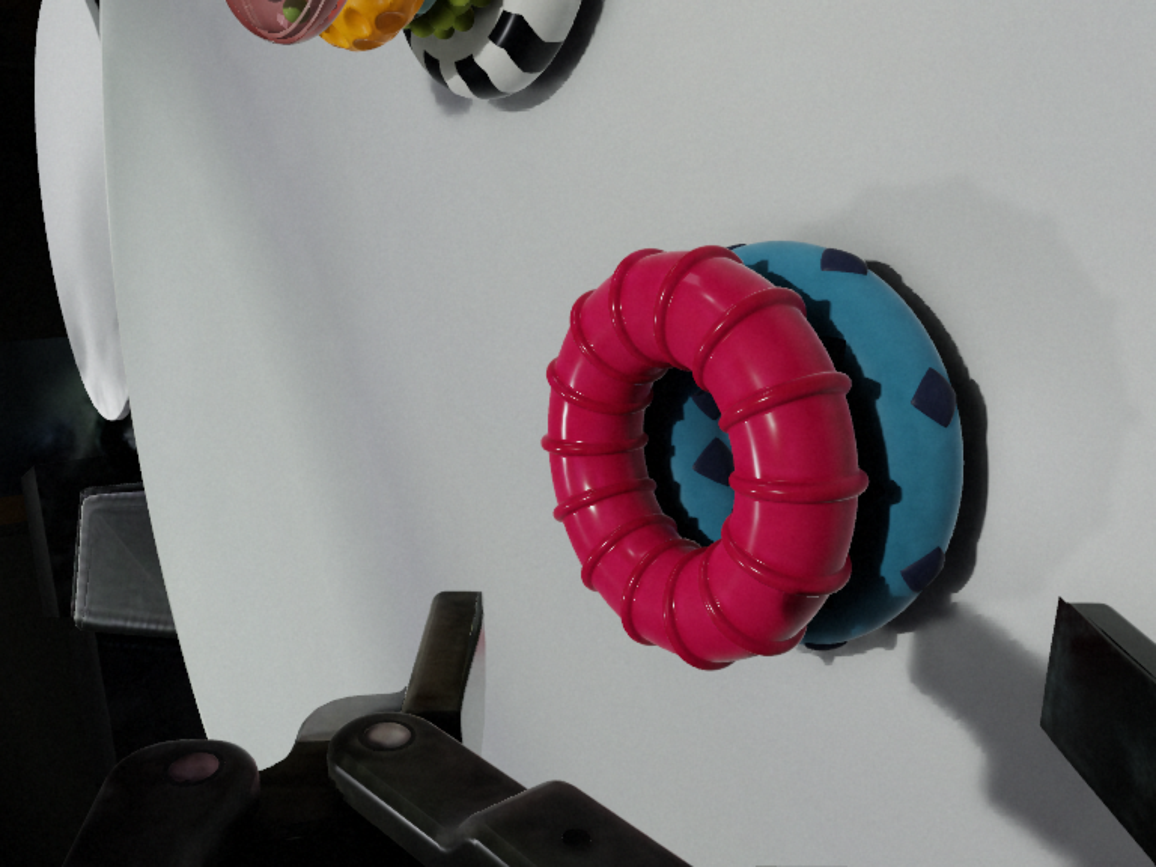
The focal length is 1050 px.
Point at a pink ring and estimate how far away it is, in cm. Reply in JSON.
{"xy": [787, 477], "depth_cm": 20.1}
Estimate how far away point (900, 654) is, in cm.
25.1
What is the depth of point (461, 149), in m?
0.387
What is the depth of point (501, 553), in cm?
40.2
